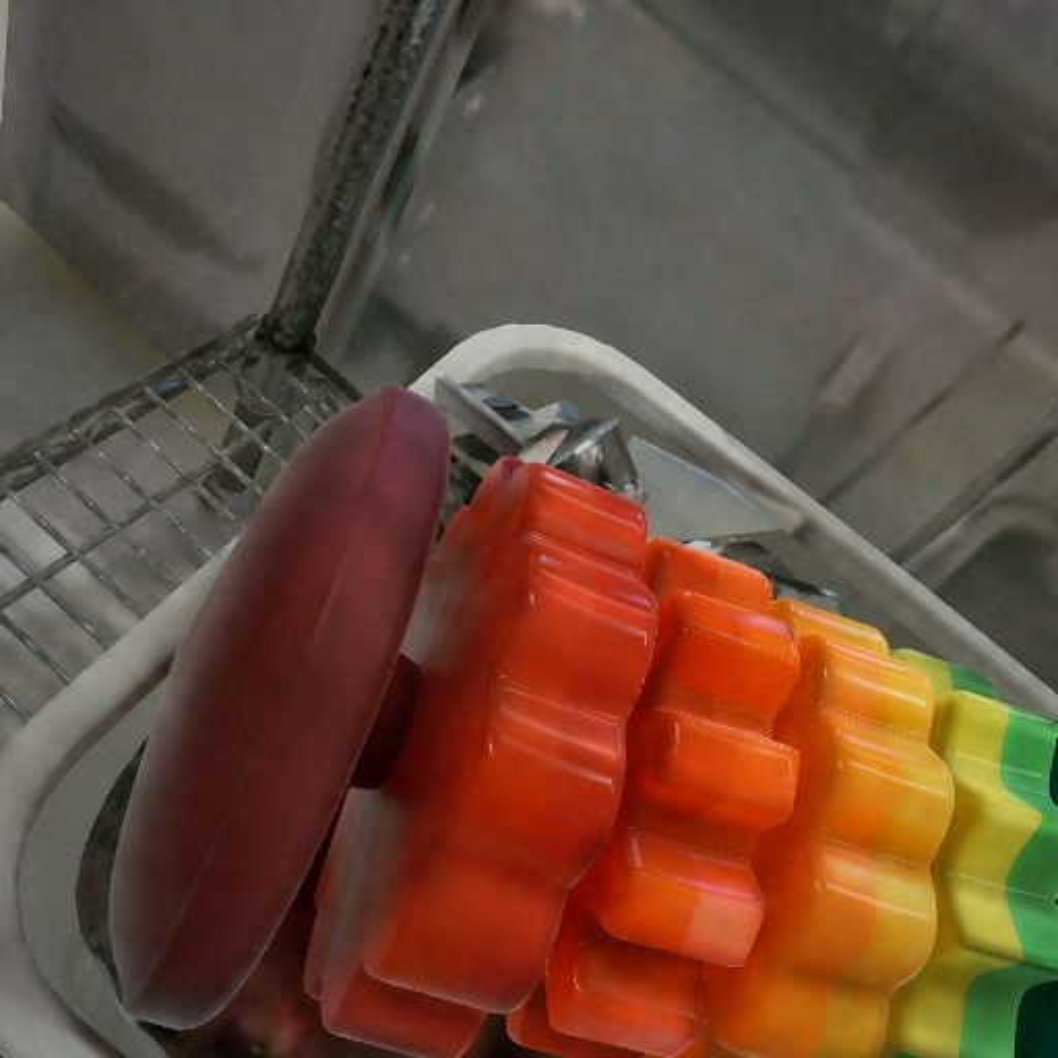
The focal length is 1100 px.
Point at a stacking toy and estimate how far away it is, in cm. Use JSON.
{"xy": [327, 670], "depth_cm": 19.5}
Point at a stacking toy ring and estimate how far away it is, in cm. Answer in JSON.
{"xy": [484, 842], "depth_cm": 20.8}
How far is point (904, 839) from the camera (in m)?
0.23
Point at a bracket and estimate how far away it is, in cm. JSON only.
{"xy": [484, 410], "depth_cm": 35.2}
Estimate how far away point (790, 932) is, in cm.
22.6
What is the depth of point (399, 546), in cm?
20.8
